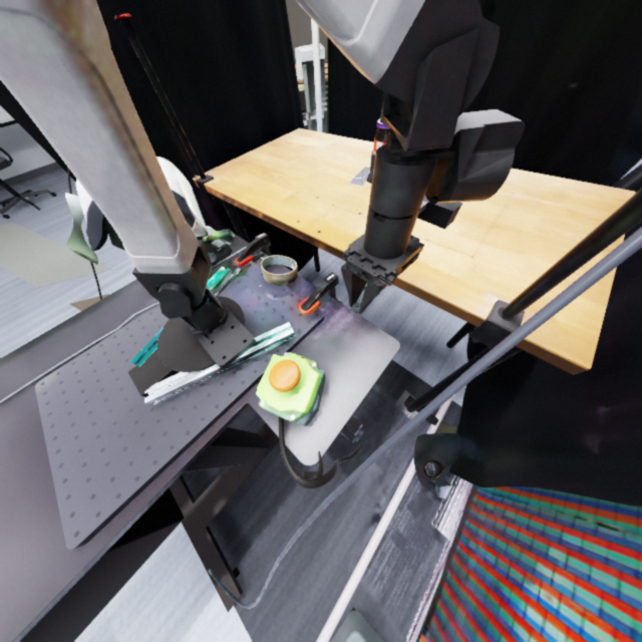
Ranking the stop button near (303, 378) and pixel (464, 445) by depth, the farther comes out as pixel (464, 445).
Between pixel (577, 509) and pixel (76, 38), the more distant from the lens is pixel (577, 509).
A straight line from pixel (574, 25) to pixel (18, 563) would be 61.3 inches long.
In camera coordinates, pixel (18, 563) has a depth of 10.1 inches.
Pixel (574, 25) is at a depth of 21.9 inches.
